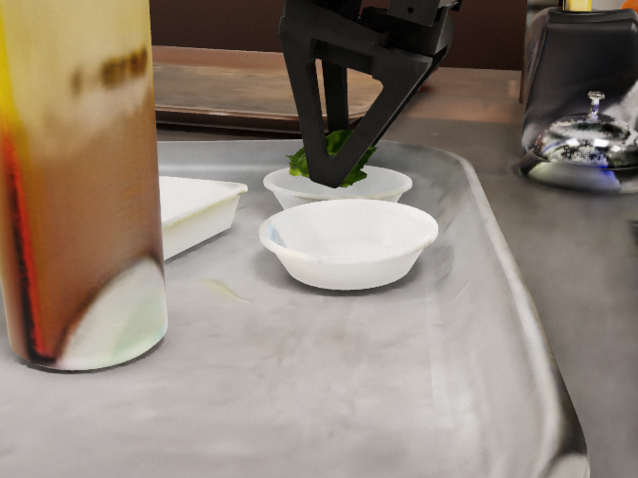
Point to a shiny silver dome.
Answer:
(602, 148)

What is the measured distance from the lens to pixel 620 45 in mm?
529

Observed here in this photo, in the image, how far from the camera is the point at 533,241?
407 mm

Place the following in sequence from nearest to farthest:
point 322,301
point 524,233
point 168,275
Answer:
point 322,301 < point 168,275 < point 524,233

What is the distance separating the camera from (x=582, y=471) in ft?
0.60

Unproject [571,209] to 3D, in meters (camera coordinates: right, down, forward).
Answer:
(0.136, -0.016, 0.459)

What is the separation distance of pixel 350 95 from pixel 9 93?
568 mm

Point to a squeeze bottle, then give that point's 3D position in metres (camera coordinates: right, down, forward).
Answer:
(78, 232), at (-0.071, -0.002, 0.254)

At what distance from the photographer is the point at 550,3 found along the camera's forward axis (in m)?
0.74

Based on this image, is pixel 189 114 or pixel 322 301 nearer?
pixel 322 301

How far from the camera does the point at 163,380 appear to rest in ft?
0.88

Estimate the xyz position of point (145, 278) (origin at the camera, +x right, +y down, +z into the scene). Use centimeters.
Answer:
(-5.5, 1.3, 27.4)

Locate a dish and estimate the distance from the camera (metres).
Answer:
(337, 232), 0.387 metres

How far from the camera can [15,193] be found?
0.825 ft

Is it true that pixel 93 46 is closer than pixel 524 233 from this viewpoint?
Yes

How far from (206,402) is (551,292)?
0.16 metres

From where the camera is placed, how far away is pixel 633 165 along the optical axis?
49.6 centimetres

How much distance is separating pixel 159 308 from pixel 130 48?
86mm

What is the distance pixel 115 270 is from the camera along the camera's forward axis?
26.4cm

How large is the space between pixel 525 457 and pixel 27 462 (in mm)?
128
